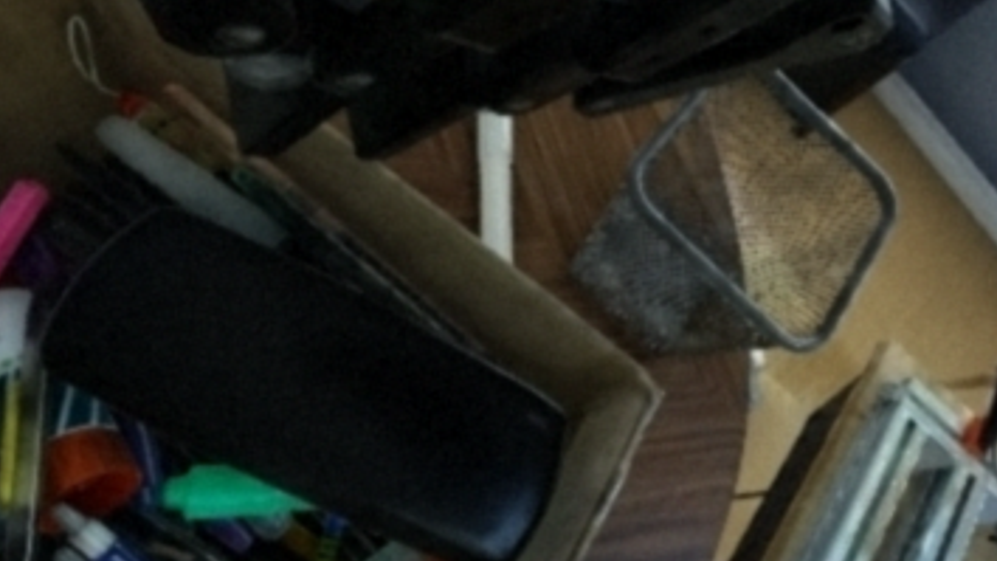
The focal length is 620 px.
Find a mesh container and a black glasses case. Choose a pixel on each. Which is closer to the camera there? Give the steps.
Mesh container: pixel (660, 325), depth ≈ 28.5 cm
Black glasses case: pixel (404, 401), depth ≈ 19.0 cm
Depths: 19.0 < 28.5
Answer: black glasses case
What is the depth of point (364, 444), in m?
0.184
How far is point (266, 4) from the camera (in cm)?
6.6
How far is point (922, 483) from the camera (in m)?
0.590
